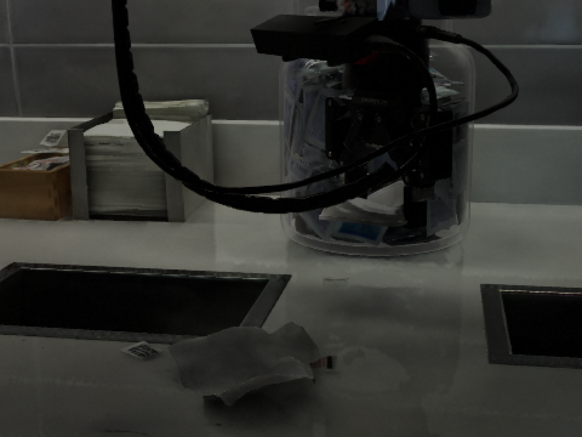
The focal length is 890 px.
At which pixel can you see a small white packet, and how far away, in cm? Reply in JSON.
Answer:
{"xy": [142, 352], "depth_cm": 67.2}

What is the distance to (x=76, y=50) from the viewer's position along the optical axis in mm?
1233

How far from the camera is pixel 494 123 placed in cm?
115.8

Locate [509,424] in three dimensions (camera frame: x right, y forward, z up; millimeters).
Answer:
(139, 560, -130)

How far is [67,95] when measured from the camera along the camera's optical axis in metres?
1.254

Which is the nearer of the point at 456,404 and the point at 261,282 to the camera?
the point at 456,404

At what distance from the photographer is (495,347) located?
679 mm

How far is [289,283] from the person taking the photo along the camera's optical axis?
2.763ft

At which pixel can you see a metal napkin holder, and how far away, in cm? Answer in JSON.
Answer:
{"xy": [183, 199], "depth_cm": 106.5}

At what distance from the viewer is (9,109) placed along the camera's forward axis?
1276mm

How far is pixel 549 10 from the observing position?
110.7 centimetres

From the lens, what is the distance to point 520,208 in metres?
1.135

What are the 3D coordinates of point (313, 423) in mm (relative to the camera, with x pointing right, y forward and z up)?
(14, 565, -130)

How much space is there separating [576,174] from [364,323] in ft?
1.721

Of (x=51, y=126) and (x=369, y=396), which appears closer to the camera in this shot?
(x=369, y=396)

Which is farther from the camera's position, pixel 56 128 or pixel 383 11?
pixel 56 128

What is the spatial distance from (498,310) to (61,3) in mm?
770

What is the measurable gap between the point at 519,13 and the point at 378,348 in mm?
603

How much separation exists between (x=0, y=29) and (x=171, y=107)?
11.07 inches

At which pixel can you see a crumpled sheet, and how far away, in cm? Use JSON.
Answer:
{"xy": [244, 370], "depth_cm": 62.9}
